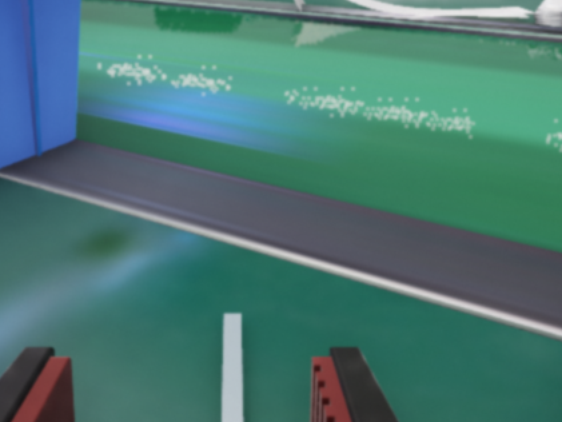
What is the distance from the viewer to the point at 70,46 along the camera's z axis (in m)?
0.22

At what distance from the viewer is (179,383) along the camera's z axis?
129mm

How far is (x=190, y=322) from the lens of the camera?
0.478 ft

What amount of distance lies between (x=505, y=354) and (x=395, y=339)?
0.081 feet

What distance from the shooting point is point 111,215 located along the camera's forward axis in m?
0.19

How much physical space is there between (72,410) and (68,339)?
5.0 centimetres

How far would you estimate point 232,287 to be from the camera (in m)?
0.16

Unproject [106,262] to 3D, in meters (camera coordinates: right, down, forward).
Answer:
(-0.051, 0.015, 0.166)

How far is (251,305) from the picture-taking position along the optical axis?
0.500 feet

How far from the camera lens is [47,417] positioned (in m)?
0.08

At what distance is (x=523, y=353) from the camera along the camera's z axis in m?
0.14

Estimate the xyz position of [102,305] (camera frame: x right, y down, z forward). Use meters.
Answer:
(-0.047, 0.024, 0.150)

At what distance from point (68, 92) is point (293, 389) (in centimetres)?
15.9

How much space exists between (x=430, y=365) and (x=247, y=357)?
0.04 metres

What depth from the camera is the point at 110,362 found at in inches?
5.24

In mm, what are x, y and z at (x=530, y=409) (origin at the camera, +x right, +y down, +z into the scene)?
(51, 40, 128)
